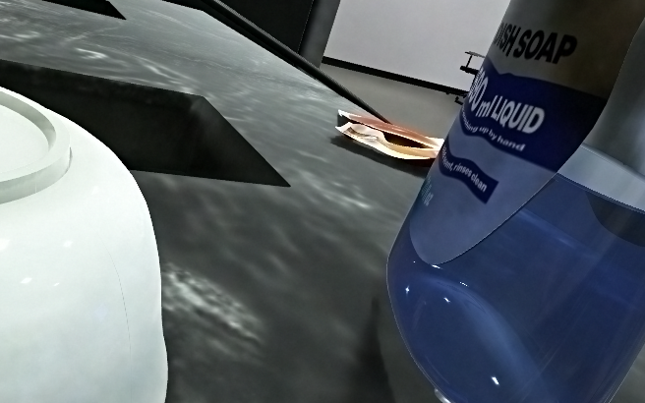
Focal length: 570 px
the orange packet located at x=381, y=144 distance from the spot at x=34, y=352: 31 cm
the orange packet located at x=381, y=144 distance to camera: 37 cm
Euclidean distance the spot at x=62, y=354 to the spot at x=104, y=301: 1 cm
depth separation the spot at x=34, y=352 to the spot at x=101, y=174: 3 cm
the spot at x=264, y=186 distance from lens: 26 cm
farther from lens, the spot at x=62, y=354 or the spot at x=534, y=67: The spot at x=534, y=67
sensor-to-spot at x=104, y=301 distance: 8 cm
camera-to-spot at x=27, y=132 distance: 10 cm
